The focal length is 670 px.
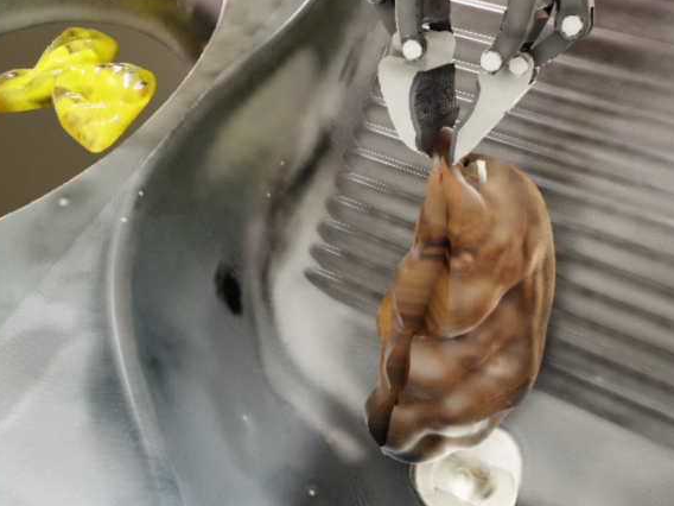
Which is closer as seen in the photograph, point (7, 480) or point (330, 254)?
point (7, 480)

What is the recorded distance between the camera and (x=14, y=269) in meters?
0.357

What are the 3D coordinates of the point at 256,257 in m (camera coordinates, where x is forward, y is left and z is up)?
(0.450, 0.054, -0.003)

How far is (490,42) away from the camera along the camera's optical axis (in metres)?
0.452

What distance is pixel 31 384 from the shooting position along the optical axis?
31.8cm

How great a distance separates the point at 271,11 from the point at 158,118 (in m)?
0.110

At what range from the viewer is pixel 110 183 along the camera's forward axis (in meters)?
0.380

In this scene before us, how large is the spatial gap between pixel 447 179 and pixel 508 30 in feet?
0.234

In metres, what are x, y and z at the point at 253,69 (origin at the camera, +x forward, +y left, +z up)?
(0.425, 0.054, 0.117)

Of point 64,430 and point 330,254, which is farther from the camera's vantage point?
point 330,254

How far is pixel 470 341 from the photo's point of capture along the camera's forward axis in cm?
34.3

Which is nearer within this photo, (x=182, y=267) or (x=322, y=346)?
(x=182, y=267)

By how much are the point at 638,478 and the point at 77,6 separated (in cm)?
66.8

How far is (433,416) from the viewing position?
355 mm

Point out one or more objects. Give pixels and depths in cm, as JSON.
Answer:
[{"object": "wet yellow garment", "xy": [102, 100], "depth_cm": 61.0}, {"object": "white drain plug", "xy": [456, 480], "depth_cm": 39.6}, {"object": "brown cloth", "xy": [470, 236], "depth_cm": 30.4}]

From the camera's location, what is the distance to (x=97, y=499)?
284 millimetres

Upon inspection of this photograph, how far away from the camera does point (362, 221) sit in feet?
1.466

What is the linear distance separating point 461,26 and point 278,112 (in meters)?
0.144
